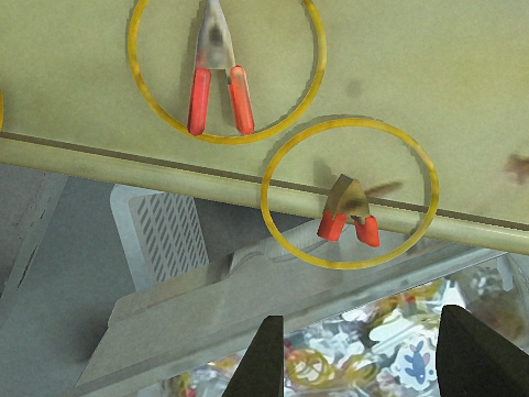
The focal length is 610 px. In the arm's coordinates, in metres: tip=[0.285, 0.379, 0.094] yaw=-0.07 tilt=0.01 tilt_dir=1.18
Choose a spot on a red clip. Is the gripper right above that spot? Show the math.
Red clip: at (366, 229)
Where the gripper would land: (337, 206)
Gap right in the image ~ 0.009 m
Gap up in the image ~ -0.008 m
Image right, in the arm's axes = (cos(yaw), sin(yaw)) = (cos(-0.07), sin(-0.07)) = (0.998, -0.070)
Image up, in the arm's axes = (-sin(yaw), cos(yaw)) = (0.070, 0.998)
Move = gap right * image right + gap up * image up = 0.009 * (0.998, -0.070) + (-0.008) * (0.070, 0.998) = (0.008, -0.009) m
Goal = tip + move = (0.285, 0.379) + (0.008, -0.009) = (0.293, 0.370) m
Distance to move = sqrt(0.008**2 + (-0.009)**2) = 0.012 m
Lined up (within 0.02 m)? 0.012 < 0.02, so yes
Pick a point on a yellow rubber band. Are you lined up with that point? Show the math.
Yellow rubber band: at (311, 8)
Where the gripper would land: (337, 206)
Gap right in the image ~ -0.007 m
Gap up in the image ~ 0.049 m
Image right, in the arm's axes = (cos(yaw), sin(yaw)) = (cos(-0.07), sin(-0.07)) = (0.998, -0.070)
Image up, in the arm's axes = (-sin(yaw), cos(yaw)) = (0.070, 0.998)
Move = gap right * image right + gap up * image up = -0.007 * (0.998, -0.070) + 0.049 * (0.070, 0.998) = (-0.004, 0.049) m
Goal = tip + move = (0.285, 0.379) + (-0.004, 0.049) = (0.281, 0.428) m
Distance to move = sqrt((-0.004)**2 + 0.049**2) = 0.049 m
Lined up (within 0.02 m)? 0.049 >= 0.02, so no
